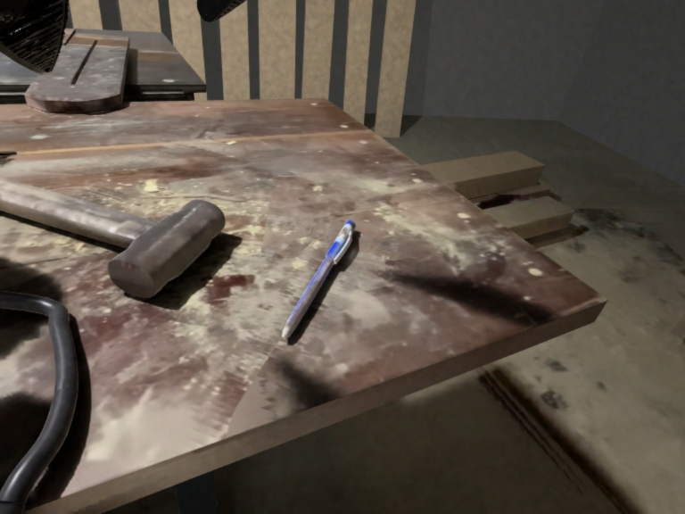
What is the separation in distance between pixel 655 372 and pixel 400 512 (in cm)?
111.8

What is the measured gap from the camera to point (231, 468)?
1067 mm

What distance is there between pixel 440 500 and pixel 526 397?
18.81 inches

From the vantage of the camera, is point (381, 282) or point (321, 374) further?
point (381, 282)

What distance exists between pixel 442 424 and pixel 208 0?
123.7cm

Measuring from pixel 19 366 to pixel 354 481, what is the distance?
3.296 feet

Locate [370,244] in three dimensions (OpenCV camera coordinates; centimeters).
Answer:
(2.4, -1.1, 36.6)

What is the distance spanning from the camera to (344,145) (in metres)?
0.55

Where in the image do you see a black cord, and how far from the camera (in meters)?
[65, 378], 0.212 meters

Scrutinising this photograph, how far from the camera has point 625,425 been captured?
1327mm

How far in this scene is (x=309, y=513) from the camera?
3.287 feet

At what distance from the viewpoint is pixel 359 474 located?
109.1 centimetres

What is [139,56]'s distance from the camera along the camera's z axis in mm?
823

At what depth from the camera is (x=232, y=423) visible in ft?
0.71

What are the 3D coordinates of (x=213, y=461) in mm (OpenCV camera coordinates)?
(-65, 103, 216)

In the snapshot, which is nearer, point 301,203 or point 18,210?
point 18,210

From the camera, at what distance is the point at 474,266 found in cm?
35.8

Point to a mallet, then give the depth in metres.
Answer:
(144,271), 0.264 metres
